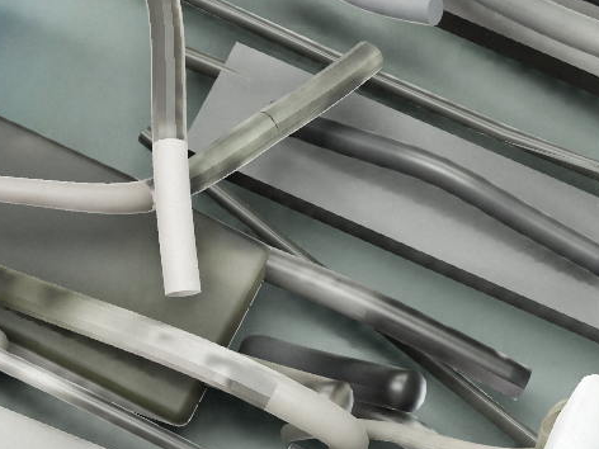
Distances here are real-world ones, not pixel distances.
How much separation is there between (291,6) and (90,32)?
56 mm

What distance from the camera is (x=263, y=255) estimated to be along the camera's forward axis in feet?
1.446

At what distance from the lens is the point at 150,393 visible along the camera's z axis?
1.404 ft

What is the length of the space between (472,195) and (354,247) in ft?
0.151

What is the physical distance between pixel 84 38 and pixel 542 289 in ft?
0.477

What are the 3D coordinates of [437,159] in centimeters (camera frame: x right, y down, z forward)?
(3.5, -1.6, 44.8)

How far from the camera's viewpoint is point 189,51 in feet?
1.600

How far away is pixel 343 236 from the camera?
48.1cm

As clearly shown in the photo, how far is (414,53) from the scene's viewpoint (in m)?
0.499

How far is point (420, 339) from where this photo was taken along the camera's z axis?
43.5 cm

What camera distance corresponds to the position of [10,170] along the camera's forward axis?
1.454ft

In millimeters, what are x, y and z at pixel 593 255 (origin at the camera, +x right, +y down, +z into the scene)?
(74, 8, 450)

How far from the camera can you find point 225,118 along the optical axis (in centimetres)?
48.1

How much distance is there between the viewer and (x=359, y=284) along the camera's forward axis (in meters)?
0.438

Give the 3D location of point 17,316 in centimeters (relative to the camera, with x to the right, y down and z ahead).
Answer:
(-6.7, 2.2, 43.1)
